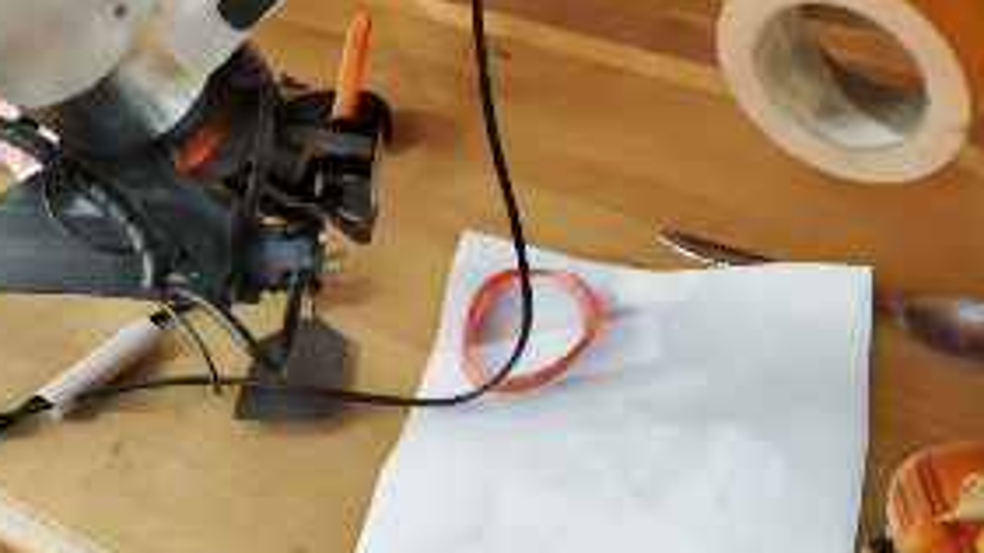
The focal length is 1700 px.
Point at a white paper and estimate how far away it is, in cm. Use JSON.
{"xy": [674, 519], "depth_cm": 75.6}
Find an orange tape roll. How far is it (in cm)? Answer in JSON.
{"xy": [971, 26], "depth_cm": 71.3}
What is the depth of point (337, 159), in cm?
73.4
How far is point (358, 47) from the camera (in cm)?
103.0
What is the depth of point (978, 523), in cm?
67.2
